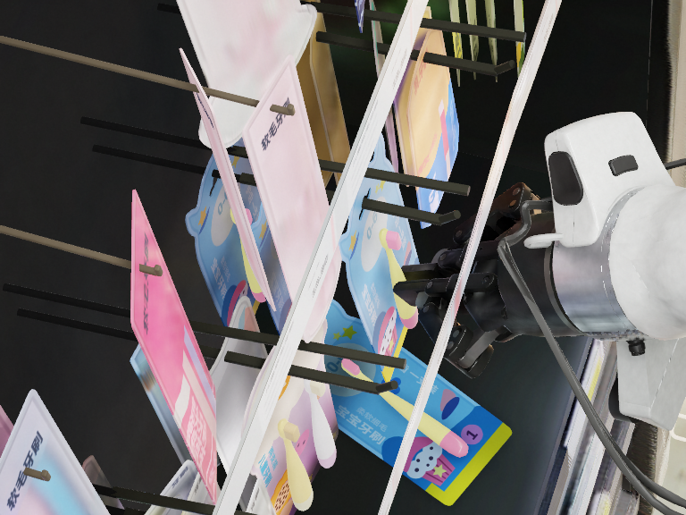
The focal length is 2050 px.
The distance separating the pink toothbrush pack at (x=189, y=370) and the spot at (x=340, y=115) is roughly 42 cm.
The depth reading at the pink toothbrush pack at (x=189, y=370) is 103 cm.
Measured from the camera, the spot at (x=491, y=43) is 147 cm away.
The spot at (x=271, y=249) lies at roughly 129 cm from the camera.
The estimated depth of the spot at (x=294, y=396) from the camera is 126 cm.
